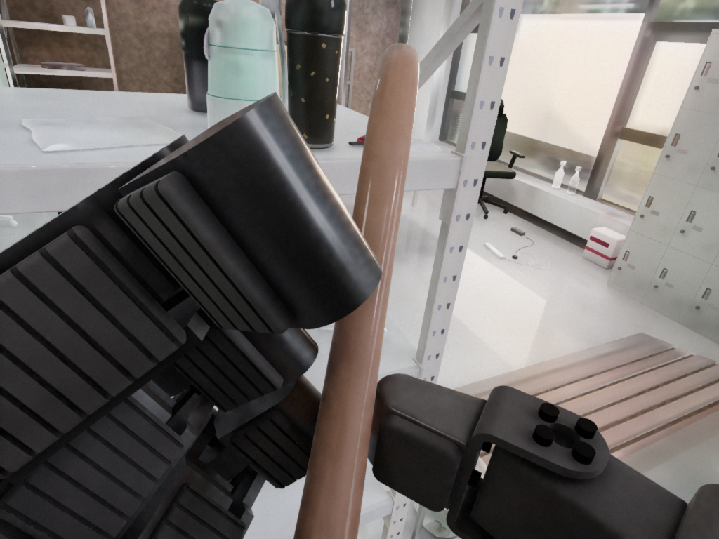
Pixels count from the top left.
measured distance the white sheet at (45, 130) to the light brown clothes hanger at (361, 354) (metres) = 0.661
the spot at pixel (647, 476) to the white metal shelving rack at (494, 33) straight line (metres) = 1.732
the spot at pixel (386, 524) distance from the spot at pixel (395, 181) (metres) = 1.246
